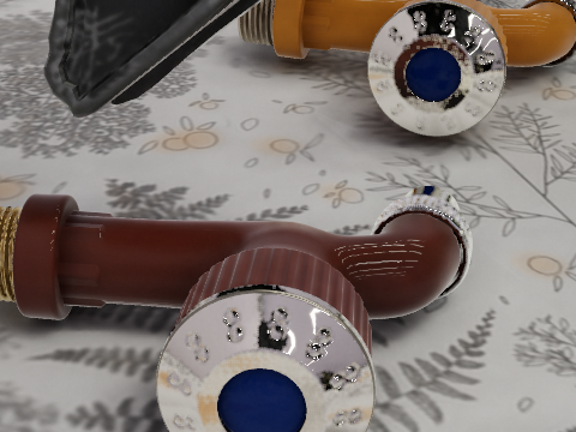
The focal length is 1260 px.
Query: depth from camera for the brown water faucet near (238, 358)
A. 1000 millimeters
B. 460 millimeters
C. 212 millimeters
Result: C
Query: Identify whichever of the spot at pixel (243, 413) and the spot at pixel (473, 7) lies farther from the camera.
A. the spot at pixel (243, 413)
B. the spot at pixel (473, 7)
Result: B
Query: How much farther from the camera is the spot at pixel (5, 277) than the spot at pixel (245, 341)?
A. 55 millimeters
B. 103 millimeters
Result: A
Query: i need the depth for the spot at pixel (423, 171)
A. 147 millimeters
B. 96 millimeters
C. 349 millimeters
D. 227 millimeters
Result: C
Query: What depth would a depth sensor at the camera report for the spot at pixel (331, 341)?
A. 68 millimeters
B. 214 millimeters
C. 121 millimeters
Result: B
